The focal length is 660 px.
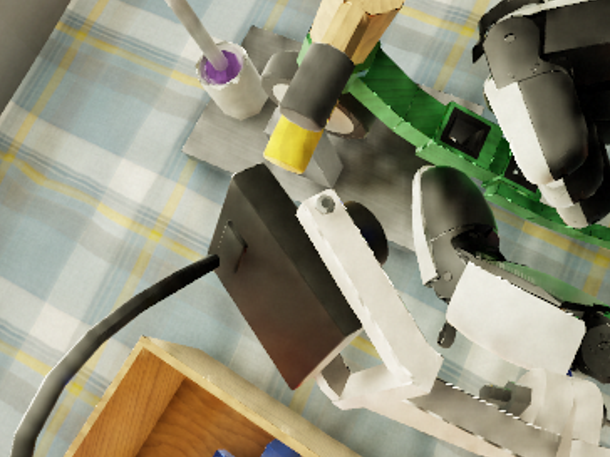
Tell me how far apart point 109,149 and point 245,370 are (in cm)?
15.4

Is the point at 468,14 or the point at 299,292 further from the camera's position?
the point at 468,14

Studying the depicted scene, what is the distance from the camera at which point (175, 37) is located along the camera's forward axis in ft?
1.321

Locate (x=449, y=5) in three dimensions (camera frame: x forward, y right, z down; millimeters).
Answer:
(366, 82, -127)

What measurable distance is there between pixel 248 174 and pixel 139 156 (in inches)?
10.81

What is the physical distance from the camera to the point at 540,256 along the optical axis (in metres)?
0.318

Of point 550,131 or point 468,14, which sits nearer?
point 550,131

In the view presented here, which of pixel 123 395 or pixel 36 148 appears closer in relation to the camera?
pixel 123 395

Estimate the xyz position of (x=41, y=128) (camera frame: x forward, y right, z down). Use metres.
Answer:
(0.406, -0.158, -0.061)

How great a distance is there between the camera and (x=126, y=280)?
1.203 ft

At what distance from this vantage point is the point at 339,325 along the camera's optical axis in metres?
0.116

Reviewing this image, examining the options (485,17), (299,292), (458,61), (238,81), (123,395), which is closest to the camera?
(299,292)

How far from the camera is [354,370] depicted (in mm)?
325

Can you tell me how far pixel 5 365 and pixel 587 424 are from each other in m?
0.323

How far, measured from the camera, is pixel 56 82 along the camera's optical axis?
0.413 m

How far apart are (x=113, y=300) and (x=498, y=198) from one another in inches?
8.32

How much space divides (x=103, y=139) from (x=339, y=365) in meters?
0.282

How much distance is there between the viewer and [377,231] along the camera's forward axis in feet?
0.466

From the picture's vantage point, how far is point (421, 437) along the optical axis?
0.307 meters

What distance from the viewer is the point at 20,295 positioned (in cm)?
37.9

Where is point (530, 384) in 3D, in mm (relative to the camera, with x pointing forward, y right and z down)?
(143, 49, 34)

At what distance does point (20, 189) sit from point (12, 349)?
9.2cm

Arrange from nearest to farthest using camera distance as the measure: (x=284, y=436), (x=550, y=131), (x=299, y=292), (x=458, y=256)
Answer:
(x=299, y=292)
(x=550, y=131)
(x=458, y=256)
(x=284, y=436)
